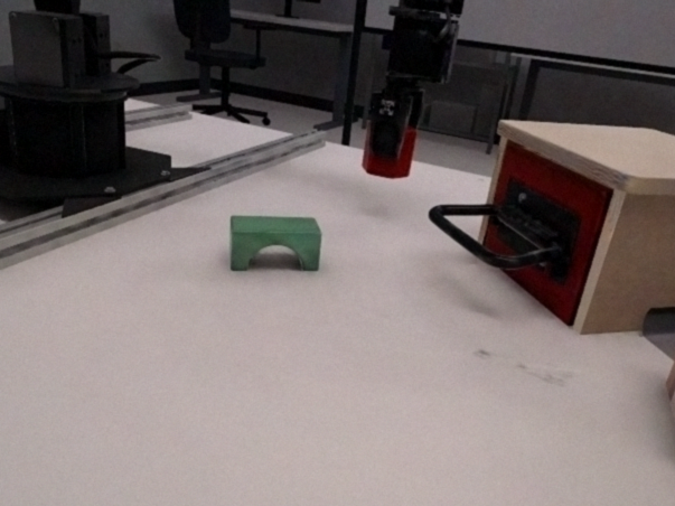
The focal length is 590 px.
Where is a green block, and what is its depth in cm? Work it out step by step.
Position in the image: (256, 234)
Opposite edges: (229, 242), (320, 242)
Span in the image = 320 − 229 = 91 px
Actual span ≈ 6.1 cm
Distance = focal length × actual span / span in the image = 590 × 6.1 / 91 = 39.5 cm
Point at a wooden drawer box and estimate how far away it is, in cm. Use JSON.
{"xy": [658, 232], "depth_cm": 34.8}
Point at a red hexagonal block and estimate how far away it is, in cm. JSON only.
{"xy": [374, 168], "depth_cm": 49.8}
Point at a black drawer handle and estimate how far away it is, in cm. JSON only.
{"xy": [546, 254], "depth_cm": 36.4}
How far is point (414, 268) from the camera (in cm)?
43.6
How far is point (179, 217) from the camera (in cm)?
47.8
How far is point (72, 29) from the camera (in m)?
0.418
